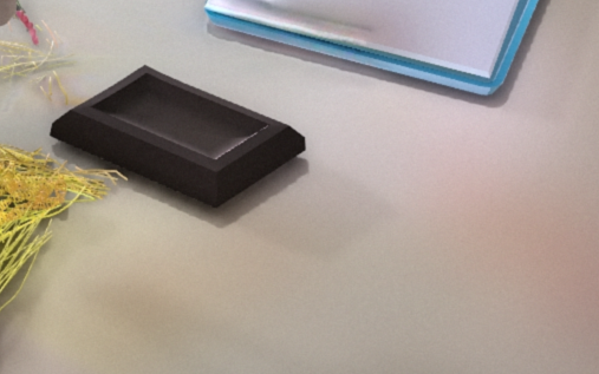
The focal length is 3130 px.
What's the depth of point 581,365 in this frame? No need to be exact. 2.1 m
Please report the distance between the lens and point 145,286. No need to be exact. 2.2 m
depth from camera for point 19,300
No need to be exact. 2.1 m
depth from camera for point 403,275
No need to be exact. 2.2 m
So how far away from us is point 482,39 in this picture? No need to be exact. 2.4 m
